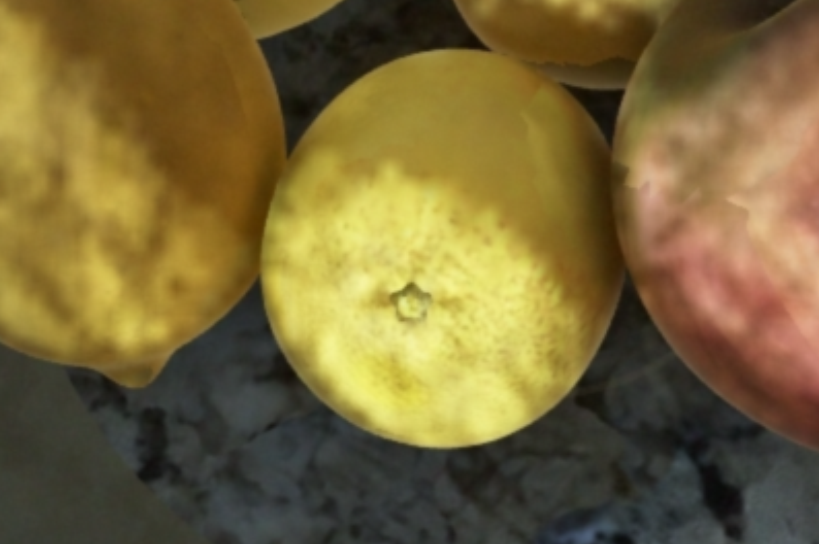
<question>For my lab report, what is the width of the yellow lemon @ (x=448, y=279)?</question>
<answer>1.9 in</answer>
